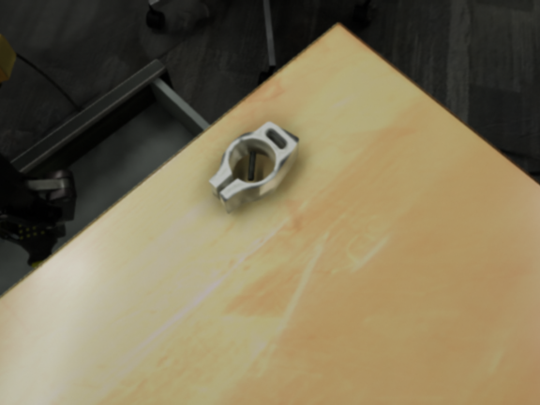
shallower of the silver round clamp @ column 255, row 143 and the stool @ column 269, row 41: silver round clamp
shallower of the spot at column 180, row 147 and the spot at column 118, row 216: spot at column 118, row 216
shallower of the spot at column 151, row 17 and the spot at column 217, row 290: spot at column 217, row 290
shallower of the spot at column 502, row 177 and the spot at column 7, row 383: spot at column 7, row 383
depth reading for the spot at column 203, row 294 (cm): 23.1
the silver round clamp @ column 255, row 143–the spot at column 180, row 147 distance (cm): 34.4
